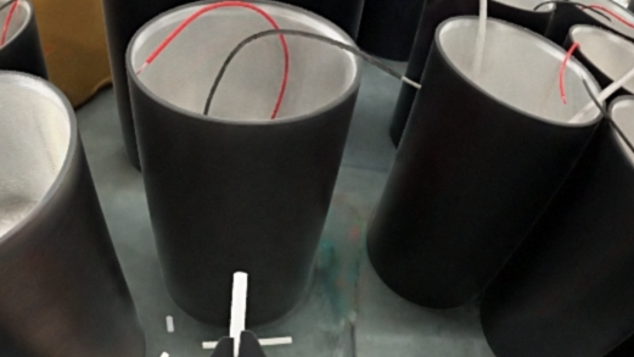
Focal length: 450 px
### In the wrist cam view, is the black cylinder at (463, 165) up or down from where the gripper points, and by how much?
up 0.011 meters

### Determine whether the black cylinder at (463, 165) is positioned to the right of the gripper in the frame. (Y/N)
Y

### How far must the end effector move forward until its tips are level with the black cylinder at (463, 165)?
approx. 0.096 meters

